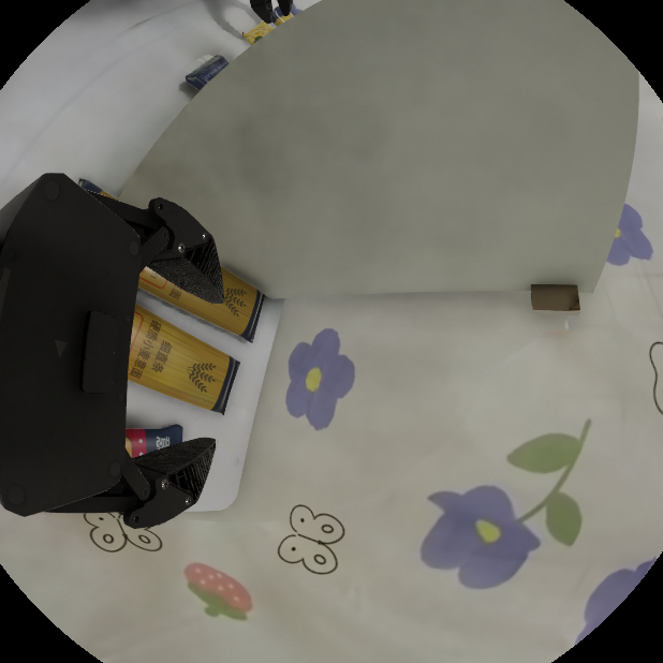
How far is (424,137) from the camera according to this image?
0.366 feet

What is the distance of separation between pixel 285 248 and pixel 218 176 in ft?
0.328

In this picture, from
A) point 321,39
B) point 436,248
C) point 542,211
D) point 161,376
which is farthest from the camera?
point 161,376

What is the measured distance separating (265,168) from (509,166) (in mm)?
147

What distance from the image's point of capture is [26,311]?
32mm

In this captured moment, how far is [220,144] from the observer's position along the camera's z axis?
0.450 ft

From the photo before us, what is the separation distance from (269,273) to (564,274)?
0.304 m

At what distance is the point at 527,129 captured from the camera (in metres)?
0.083

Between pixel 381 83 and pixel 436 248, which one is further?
pixel 436 248

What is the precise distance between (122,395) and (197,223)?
0.322ft

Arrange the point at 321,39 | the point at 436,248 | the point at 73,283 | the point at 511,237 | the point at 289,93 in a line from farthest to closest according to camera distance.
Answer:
the point at 436,248 > the point at 511,237 > the point at 289,93 > the point at 321,39 > the point at 73,283

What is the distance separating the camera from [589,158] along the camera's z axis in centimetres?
7.7

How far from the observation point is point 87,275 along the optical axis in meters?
0.051

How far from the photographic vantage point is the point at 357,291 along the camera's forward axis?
1.027 ft

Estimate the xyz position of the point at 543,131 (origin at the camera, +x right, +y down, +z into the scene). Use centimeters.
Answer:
(10.1, -9.4, 8.0)

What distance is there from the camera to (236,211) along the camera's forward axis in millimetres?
208

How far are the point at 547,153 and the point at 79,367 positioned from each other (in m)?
0.203

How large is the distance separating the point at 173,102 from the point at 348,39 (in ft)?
1.093

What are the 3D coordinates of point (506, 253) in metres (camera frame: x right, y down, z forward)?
(0.134, -0.059, 0.178)

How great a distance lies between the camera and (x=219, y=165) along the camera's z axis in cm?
15.7

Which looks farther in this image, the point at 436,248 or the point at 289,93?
the point at 436,248

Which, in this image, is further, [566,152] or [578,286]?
[578,286]

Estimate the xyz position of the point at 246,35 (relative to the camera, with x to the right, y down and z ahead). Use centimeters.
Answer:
(-15.8, -55.5, 29.0)
